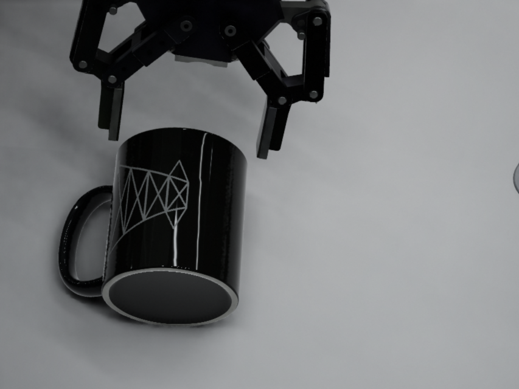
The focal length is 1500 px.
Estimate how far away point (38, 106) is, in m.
1.01
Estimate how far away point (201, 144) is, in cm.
90.9
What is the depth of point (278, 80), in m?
0.88
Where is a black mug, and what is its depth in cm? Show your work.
Pixel: (198, 279)
Edge pixels: (145, 322), (158, 128)
Apparent size = √((158 - 145)² + (322 - 128)²) = 194 px
Actual size ≈ 12.1 cm
Depth = focal length × actual size / apparent size = 1500 × 12.1 / 194 = 93.6 cm
